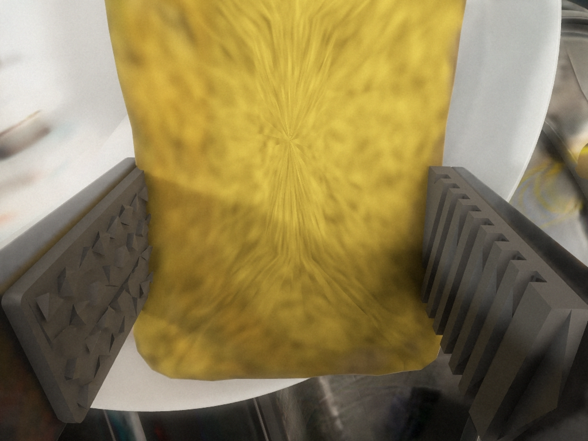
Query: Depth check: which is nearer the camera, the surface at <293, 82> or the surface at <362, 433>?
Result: surface at <293, 82>
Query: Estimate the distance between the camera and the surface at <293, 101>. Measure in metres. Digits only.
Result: 0.064
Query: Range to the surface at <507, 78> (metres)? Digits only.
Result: 0.110
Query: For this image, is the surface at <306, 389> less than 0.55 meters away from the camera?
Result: yes
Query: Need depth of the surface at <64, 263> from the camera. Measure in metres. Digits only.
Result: 0.043
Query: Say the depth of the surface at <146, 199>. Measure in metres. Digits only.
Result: 0.064
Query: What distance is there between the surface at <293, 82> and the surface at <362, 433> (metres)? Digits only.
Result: 0.357
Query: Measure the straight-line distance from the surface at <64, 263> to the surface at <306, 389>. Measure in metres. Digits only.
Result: 0.319
